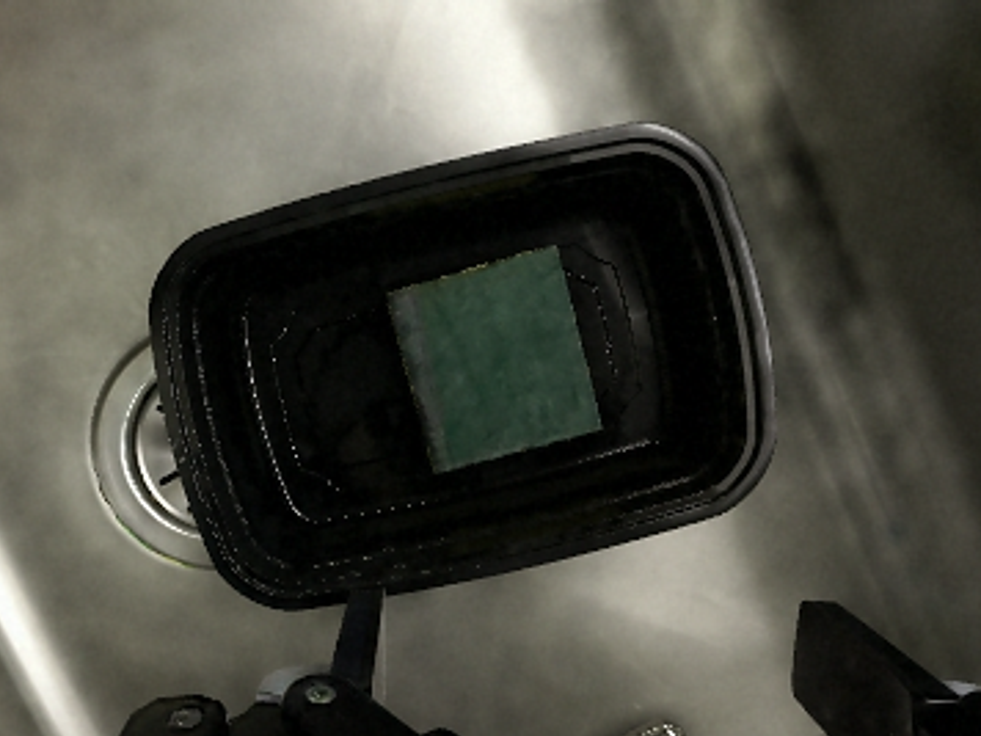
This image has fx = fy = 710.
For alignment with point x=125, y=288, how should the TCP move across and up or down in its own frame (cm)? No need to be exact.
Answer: 17 left, then 7 up
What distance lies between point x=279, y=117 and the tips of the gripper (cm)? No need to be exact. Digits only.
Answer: 24
